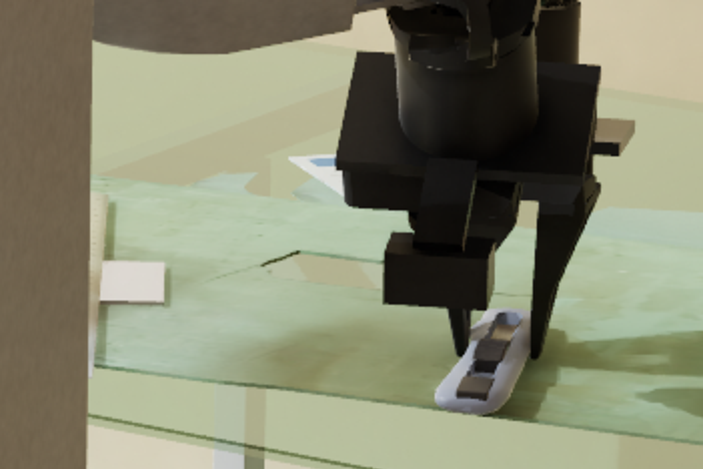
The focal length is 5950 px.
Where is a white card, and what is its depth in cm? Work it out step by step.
Location: (121, 291)
Endpoints: (102, 282), (163, 284)
Size in the image = √((163 − 102)² + (284 − 282)²) = 61 px
Physical size ≈ 2.8 cm
Depth = focal length × physical size / size in the image = 5950 × 2.8 / 61 = 273.1 cm
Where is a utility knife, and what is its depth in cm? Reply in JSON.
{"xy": [471, 393], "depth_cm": 247.9}
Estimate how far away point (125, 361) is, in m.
2.55
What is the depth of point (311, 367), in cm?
254.8
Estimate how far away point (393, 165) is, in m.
2.42
